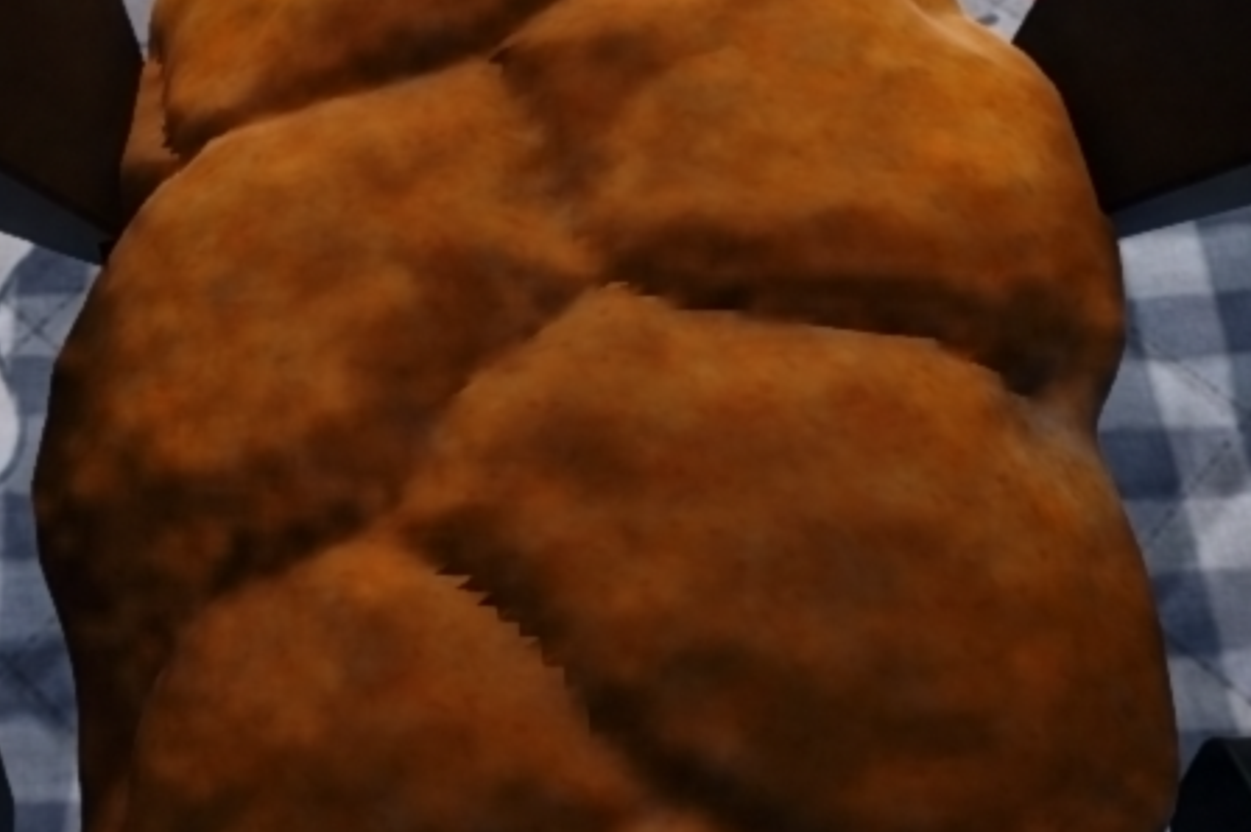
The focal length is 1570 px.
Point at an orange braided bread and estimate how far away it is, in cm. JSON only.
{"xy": [540, 788], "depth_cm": 9.5}
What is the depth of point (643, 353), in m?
0.108
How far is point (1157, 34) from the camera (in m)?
0.111
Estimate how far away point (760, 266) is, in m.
0.110
